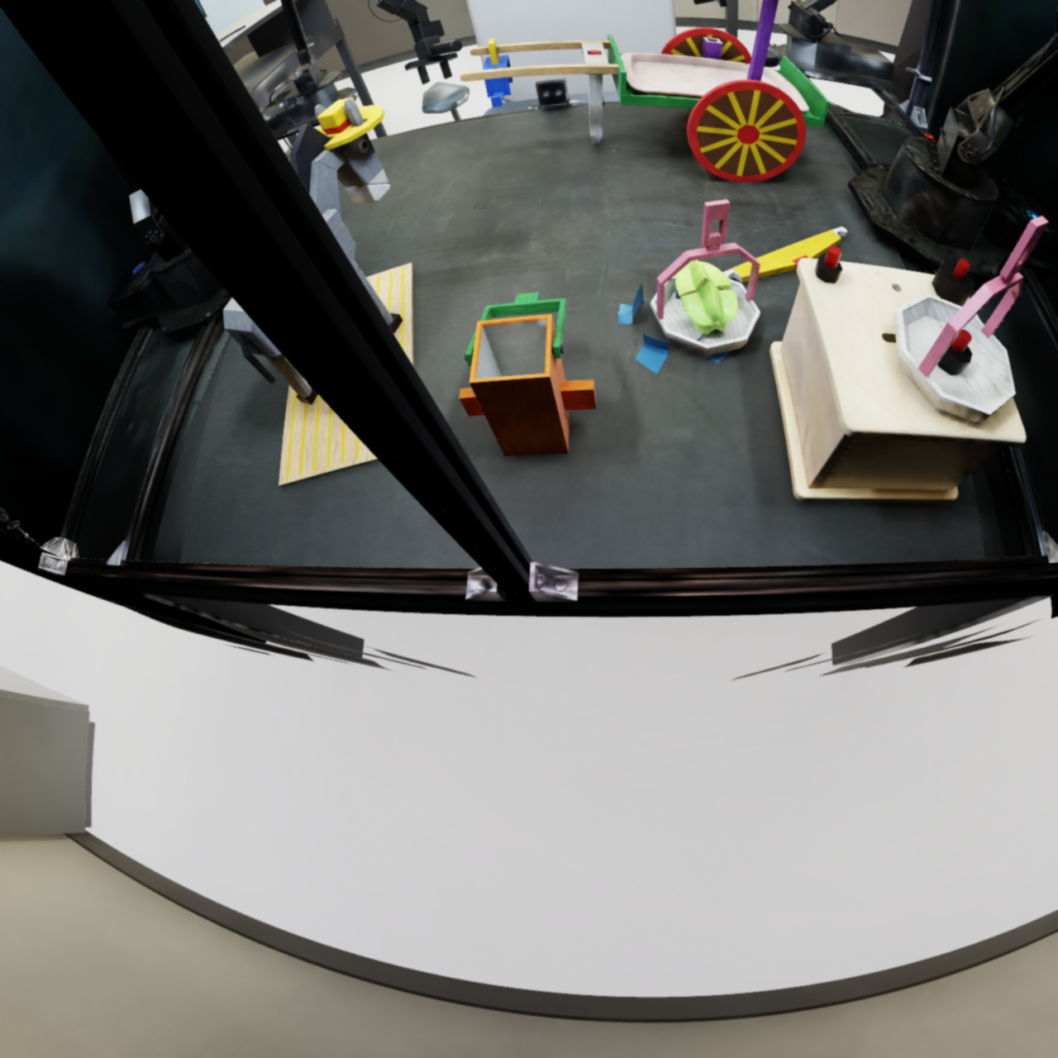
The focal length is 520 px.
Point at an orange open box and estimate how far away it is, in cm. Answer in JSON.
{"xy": [523, 391], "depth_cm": 33.1}
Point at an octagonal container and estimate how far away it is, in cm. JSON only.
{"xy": [927, 329], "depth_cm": 26.7}
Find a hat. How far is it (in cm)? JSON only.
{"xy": [335, 114], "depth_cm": 31.7}
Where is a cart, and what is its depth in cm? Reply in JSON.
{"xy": [759, 134], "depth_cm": 42.9}
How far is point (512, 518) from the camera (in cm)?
39.9
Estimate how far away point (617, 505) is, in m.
0.387
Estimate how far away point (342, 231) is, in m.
0.379
